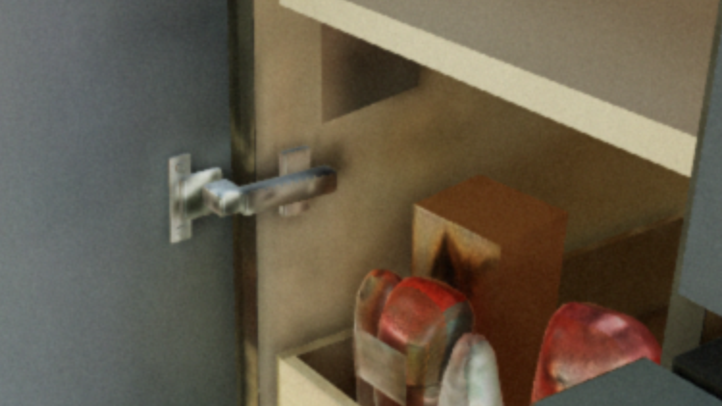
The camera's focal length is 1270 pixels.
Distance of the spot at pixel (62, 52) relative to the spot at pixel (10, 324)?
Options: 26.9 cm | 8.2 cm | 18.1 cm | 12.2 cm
18.1 cm

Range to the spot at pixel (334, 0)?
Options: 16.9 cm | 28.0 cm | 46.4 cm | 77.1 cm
77.1 cm

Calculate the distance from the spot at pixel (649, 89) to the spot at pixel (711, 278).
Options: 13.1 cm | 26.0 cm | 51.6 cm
13.1 cm

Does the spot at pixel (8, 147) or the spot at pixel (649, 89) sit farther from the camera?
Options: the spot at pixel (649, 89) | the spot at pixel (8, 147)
the spot at pixel (8, 147)

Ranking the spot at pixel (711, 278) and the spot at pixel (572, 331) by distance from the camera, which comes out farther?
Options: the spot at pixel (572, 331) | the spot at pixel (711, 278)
the spot at pixel (572, 331)

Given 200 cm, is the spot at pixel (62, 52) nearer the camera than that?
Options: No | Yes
Yes

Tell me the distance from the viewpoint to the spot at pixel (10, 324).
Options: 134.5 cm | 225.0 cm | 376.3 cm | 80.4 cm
80.4 cm

